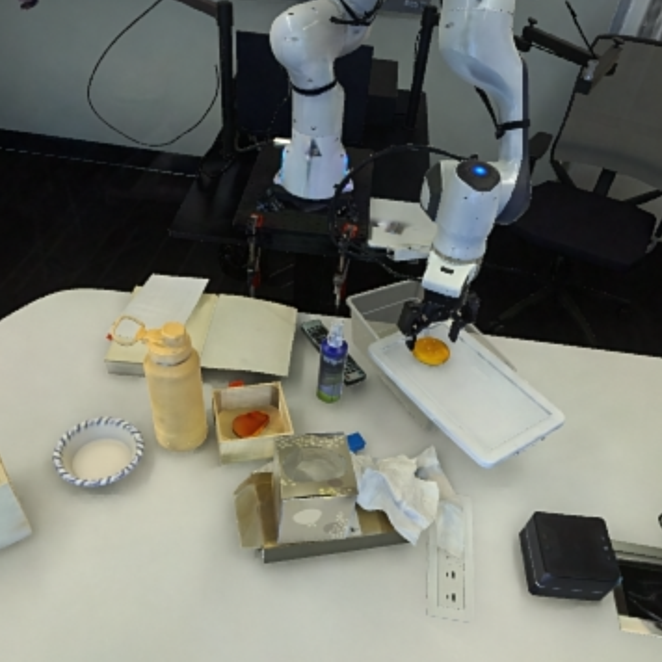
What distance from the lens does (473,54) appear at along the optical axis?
985mm

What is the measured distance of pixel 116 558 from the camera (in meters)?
0.95

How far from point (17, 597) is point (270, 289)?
1.83m

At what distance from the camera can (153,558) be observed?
953 millimetres

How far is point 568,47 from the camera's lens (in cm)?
149.0

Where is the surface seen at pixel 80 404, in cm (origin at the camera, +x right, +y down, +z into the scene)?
(-48.3, 14.4, 118.3)

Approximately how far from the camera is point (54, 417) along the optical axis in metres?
1.15

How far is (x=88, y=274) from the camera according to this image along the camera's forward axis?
2730mm

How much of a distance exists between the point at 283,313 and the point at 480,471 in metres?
0.55

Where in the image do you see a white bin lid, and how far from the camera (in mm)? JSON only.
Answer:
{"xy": [495, 424], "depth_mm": 1080}

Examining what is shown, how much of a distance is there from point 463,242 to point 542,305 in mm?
1971

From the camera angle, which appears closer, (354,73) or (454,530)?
(454,530)

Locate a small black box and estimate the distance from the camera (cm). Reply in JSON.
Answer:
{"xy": [551, 543], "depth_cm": 96.1}

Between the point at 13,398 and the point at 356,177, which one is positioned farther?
the point at 356,177

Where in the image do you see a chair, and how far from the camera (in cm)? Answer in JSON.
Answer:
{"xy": [646, 140], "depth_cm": 249.0}

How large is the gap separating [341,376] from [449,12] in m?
0.63

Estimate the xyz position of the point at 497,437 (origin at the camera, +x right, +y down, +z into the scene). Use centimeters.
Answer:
(28.2, 18.5, 105.8)

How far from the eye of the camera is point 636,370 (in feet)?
4.58

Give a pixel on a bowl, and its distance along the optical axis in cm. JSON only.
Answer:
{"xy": [86, 458], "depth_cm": 108.8}

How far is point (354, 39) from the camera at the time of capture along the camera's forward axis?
4.263 feet

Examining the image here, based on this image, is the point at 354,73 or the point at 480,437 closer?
the point at 480,437

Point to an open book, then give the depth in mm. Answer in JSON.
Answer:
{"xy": [225, 328], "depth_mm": 1325}
